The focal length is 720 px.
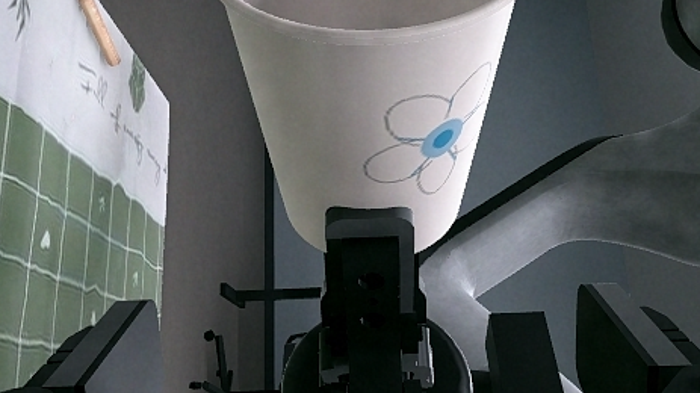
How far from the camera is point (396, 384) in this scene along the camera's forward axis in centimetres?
19.1

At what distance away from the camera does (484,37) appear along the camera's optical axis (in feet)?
0.472

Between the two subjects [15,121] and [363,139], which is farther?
[15,121]

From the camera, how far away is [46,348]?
0.519 metres

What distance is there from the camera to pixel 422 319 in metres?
0.270

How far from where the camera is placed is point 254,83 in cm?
16.3

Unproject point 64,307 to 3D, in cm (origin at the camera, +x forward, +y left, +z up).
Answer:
(55.4, 21.6, -8.4)

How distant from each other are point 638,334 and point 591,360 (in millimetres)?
21

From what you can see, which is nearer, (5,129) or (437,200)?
(437,200)

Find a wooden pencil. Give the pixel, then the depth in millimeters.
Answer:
(106, 38), 629 millimeters

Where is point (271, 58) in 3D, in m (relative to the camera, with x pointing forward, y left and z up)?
(0.146, 0.016, 0.028)

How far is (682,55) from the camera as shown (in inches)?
23.10

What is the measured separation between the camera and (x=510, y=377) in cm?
30.7

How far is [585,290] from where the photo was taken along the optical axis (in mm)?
139

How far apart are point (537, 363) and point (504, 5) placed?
0.694 ft

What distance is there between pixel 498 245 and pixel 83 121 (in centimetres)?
35.6

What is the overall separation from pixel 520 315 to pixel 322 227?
17.0cm

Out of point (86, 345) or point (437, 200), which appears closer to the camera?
point (86, 345)
